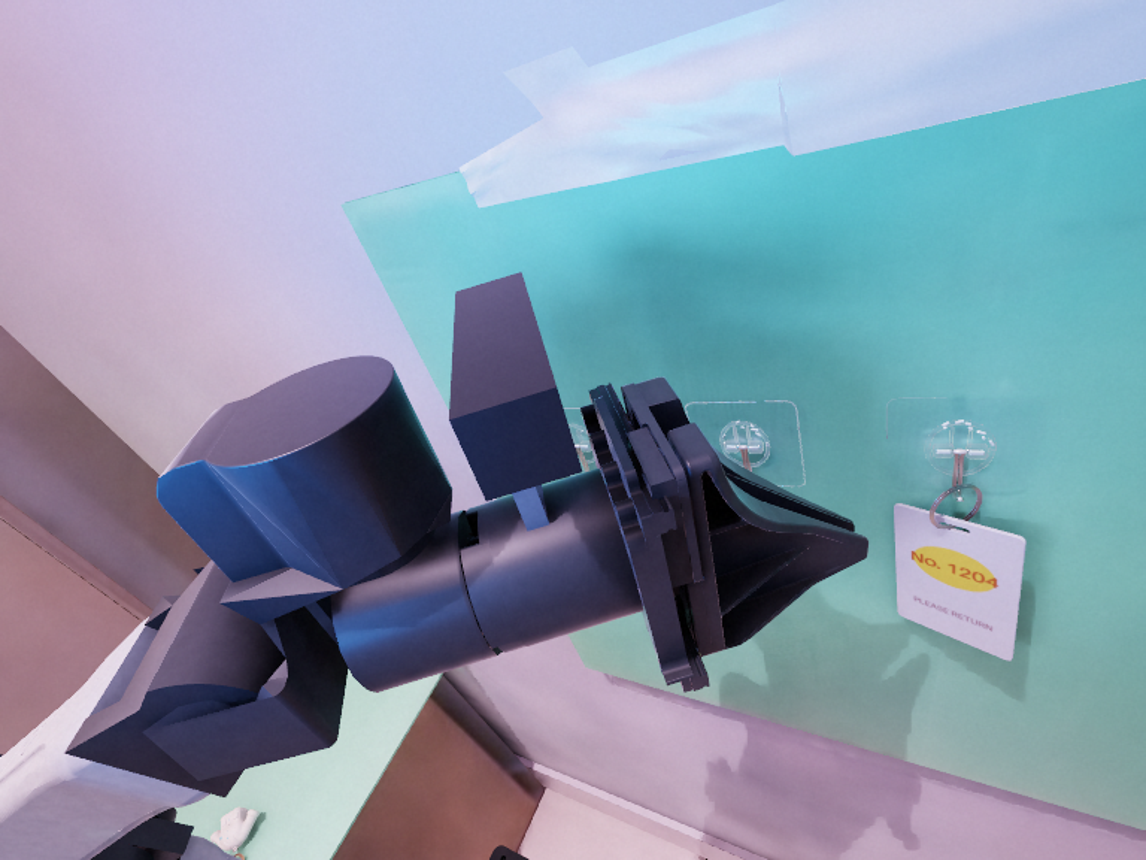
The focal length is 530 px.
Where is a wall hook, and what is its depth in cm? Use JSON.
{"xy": [937, 451], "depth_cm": 24.2}
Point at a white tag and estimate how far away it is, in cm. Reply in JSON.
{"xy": [970, 587], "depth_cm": 26.8}
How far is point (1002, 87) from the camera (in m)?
0.163
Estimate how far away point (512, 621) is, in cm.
18.3
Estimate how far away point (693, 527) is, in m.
0.168
